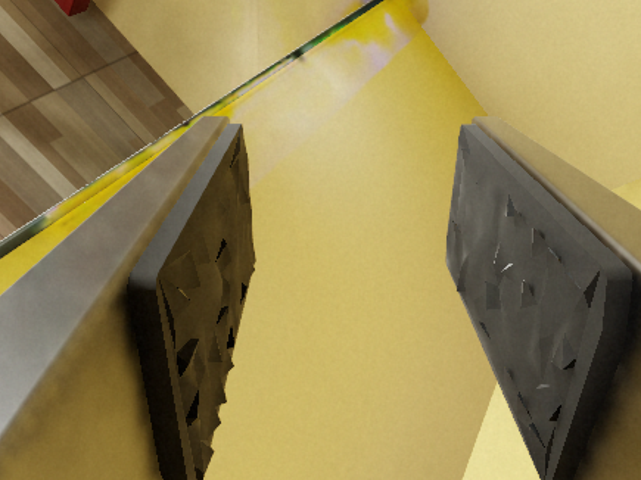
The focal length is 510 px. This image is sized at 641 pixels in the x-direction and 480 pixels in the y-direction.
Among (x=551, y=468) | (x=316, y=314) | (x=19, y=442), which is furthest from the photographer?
(x=316, y=314)

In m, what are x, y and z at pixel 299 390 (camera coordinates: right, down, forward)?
(-0.022, 0.167, 0.564)

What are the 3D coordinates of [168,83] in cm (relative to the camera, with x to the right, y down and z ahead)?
(-42.6, -44.4, 145.1)

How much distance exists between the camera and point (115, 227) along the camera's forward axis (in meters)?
0.041

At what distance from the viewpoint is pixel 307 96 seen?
0.724 metres

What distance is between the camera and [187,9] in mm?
1249

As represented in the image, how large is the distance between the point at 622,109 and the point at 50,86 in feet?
4.149

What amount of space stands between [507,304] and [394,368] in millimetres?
623

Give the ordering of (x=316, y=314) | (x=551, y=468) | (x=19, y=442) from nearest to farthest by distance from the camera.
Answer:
(x=19, y=442) < (x=551, y=468) < (x=316, y=314)

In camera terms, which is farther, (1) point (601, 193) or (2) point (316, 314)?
(2) point (316, 314)

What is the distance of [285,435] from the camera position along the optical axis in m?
0.537

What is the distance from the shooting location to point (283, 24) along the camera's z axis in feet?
3.702

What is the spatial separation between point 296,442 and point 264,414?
0.159ft

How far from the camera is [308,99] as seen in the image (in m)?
0.724

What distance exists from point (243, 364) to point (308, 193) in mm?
240

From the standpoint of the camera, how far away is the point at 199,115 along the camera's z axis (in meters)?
0.607

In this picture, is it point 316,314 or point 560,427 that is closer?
point 560,427

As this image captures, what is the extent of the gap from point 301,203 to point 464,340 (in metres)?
0.325

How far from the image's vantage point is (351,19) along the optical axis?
84.2cm

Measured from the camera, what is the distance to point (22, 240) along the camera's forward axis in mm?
458

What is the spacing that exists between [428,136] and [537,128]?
0.863 ft

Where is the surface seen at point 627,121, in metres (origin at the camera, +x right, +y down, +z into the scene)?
(0.549, -0.212, 0.869)

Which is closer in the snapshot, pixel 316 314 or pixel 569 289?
pixel 569 289
